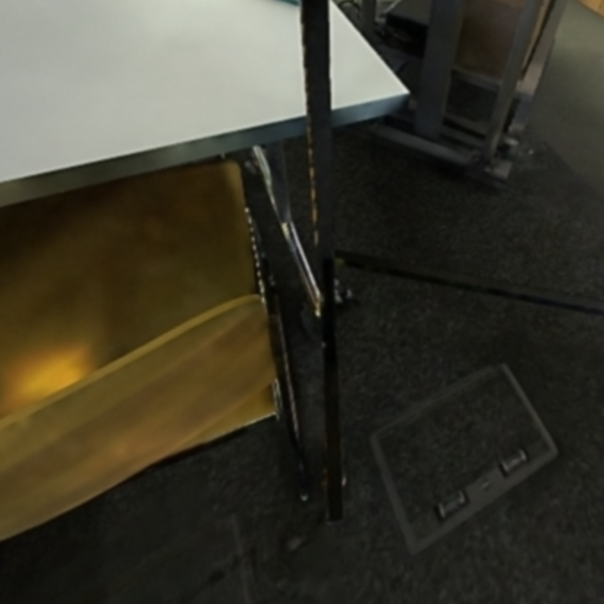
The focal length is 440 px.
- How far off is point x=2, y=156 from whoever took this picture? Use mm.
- 453 mm.
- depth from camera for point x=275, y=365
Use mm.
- 554 mm.
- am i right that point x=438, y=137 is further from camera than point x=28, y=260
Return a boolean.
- True
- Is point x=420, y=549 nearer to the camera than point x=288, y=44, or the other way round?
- Point x=288, y=44.
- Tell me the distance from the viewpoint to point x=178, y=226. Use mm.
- 779 mm.
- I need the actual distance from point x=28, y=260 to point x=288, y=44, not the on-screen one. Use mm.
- 486 mm.
